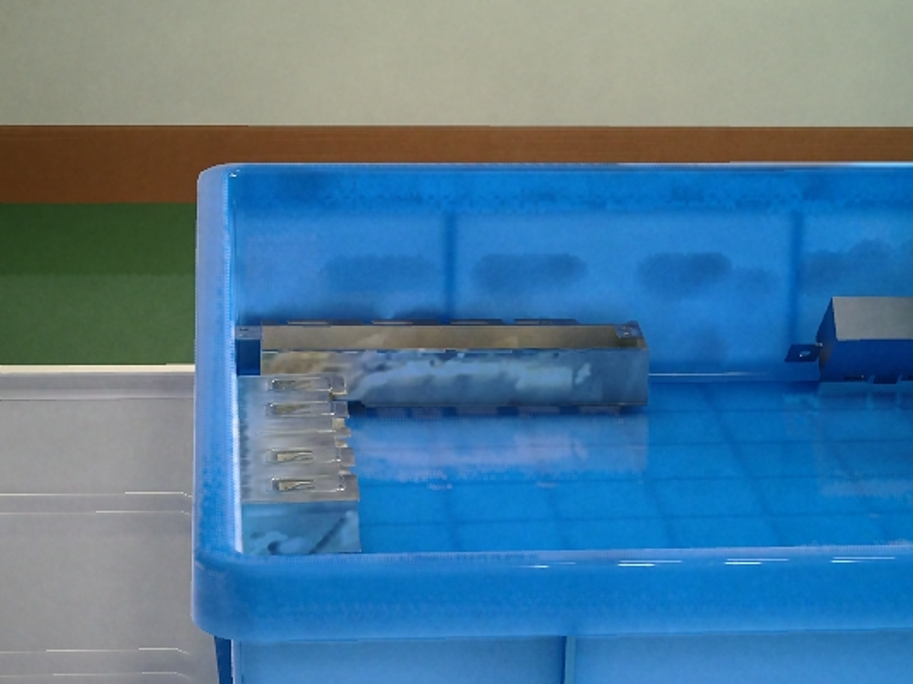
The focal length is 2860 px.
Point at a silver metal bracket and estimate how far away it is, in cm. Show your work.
Location: (619, 374)
Edges: (260, 363), (649, 363)
Apparent size = 649 - 260 = 389 px
Physical size ≈ 12.7 cm
Distance = focal length × physical size / apparent size = 2860 × 12.7 / 389 = 93.4 cm
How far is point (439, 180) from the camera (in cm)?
95.1
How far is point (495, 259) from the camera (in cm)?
96.1
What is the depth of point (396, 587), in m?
0.627
